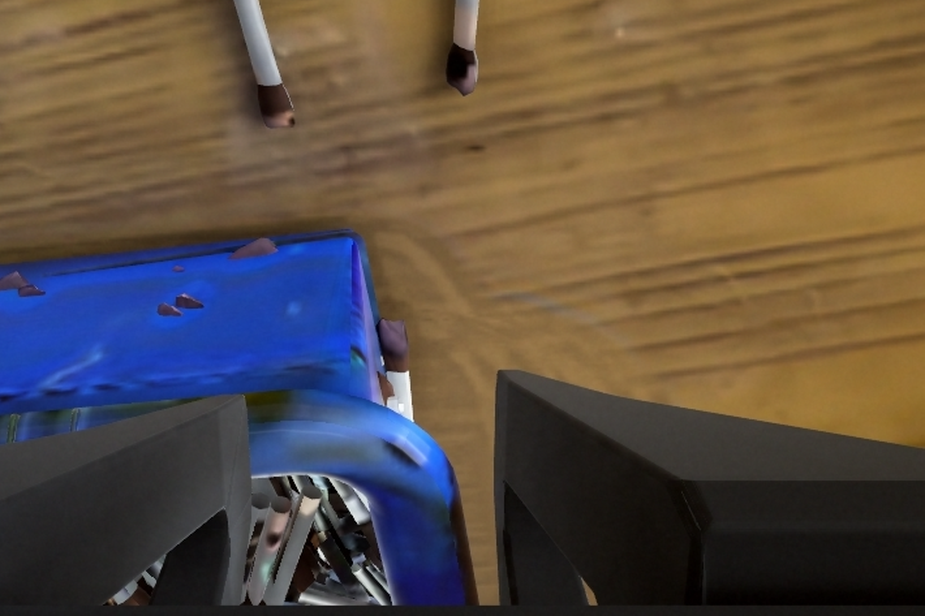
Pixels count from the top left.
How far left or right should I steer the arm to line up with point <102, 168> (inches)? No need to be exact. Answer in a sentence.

The side-to-side move that centers the gripper on point <102, 168> is 2 in to the left.

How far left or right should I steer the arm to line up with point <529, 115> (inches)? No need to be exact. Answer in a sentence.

The side-to-side move that centers the gripper on point <529, 115> is 1 in to the right.

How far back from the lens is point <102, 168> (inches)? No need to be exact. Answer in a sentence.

The distance from the camera to point <102, 168> is 8 in.

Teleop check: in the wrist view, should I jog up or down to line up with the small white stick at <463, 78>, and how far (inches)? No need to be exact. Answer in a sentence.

The up/down offset of the small white stick at <463, 78> from the tool axis, in the tool frame, is 1 in up.

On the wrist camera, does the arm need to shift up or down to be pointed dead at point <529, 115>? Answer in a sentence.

In the wrist camera frame, the gripper points at point <529, 115> by going up.

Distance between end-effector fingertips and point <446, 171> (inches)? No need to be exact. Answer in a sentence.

From the end effector fingertips to point <446, 171> it is 4 in.

